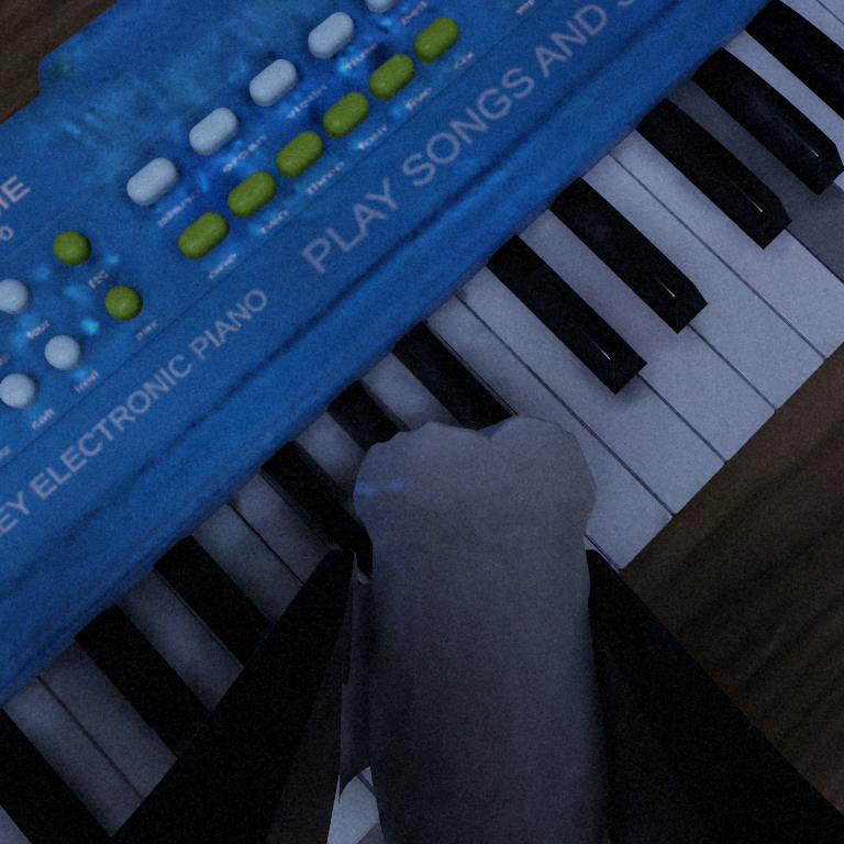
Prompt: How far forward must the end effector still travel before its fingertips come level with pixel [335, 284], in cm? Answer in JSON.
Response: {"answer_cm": 5.6}

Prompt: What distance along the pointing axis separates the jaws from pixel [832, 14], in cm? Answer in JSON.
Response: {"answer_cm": 11.8}

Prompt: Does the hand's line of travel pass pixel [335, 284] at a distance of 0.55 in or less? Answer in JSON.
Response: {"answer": false}

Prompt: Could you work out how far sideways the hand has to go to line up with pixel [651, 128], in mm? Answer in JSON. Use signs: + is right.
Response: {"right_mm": 47}

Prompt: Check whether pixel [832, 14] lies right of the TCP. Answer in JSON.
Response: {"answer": true}

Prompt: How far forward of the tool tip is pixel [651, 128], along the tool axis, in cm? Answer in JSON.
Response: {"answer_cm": 9.2}

